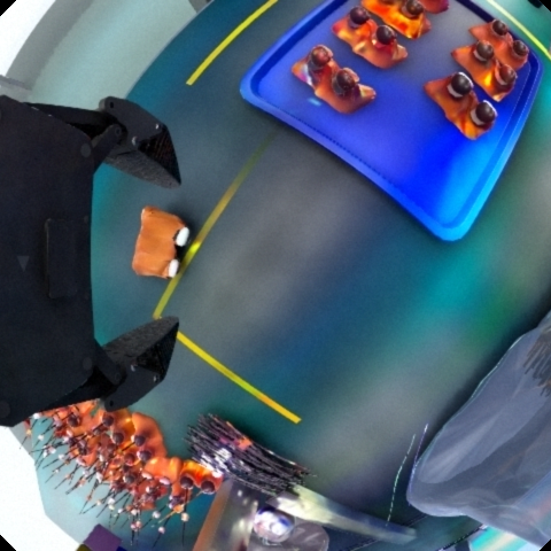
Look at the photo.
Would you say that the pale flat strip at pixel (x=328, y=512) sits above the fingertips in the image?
no
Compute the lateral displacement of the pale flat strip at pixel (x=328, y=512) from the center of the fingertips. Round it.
14 centimetres right
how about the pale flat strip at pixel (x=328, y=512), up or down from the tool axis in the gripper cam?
down
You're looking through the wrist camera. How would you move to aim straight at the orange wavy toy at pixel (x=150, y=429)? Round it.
10 centimetres left, then 23 centimetres down
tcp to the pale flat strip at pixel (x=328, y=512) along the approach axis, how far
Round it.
approximately 4 centimetres
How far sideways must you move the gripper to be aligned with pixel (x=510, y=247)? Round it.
31 centimetres right
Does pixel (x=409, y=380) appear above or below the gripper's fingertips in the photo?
below
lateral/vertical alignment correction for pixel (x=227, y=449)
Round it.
1 centimetre right, then 22 centimetres down
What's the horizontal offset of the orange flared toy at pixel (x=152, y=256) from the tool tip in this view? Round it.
5 centimetres left
